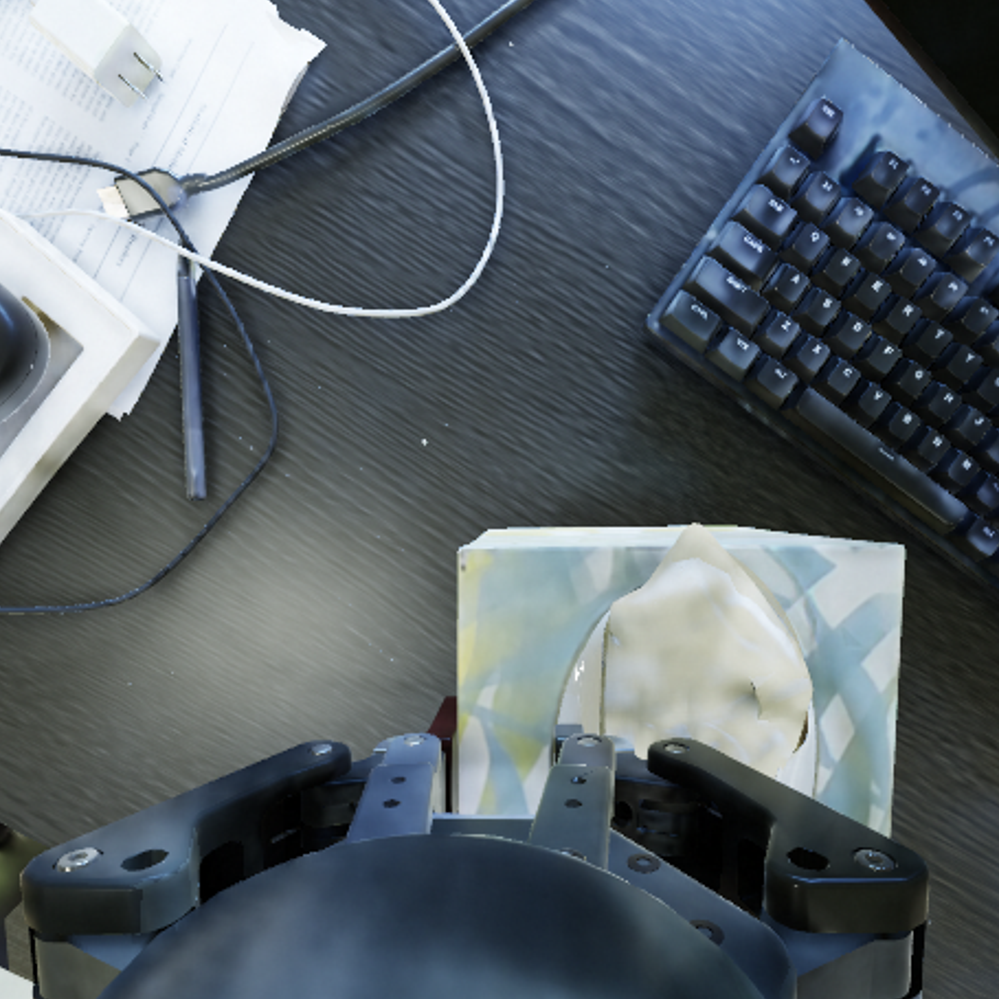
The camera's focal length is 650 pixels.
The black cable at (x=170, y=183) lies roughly 32.4 cm from the fingertips.
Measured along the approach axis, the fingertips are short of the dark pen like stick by 15.8 cm.
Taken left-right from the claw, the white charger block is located 20.3 cm left.
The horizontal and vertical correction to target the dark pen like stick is 17.5 cm left and 13.9 cm up.
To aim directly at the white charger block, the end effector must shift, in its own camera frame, up.
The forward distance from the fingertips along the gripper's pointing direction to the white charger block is 13.5 cm.
